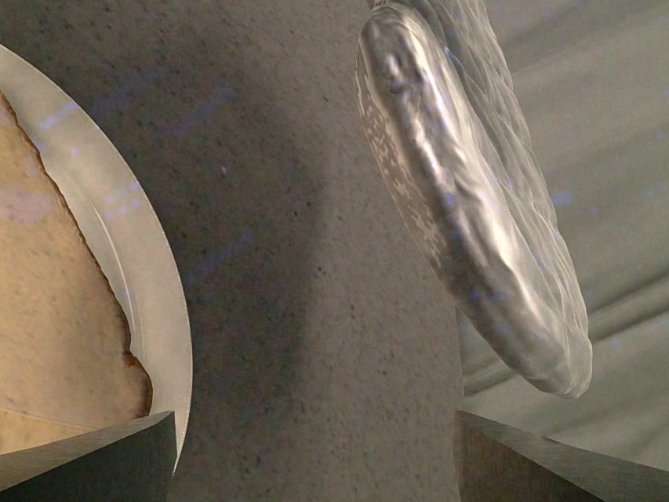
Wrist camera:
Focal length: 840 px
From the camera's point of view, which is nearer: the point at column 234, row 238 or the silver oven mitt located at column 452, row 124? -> The silver oven mitt located at column 452, row 124
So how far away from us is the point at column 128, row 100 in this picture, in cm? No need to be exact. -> Approximately 38 cm
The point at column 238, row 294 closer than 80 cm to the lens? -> Yes
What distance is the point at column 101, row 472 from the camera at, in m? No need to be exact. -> Approximately 0.13 m
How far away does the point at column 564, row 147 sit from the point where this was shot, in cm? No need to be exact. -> Approximately 64 cm
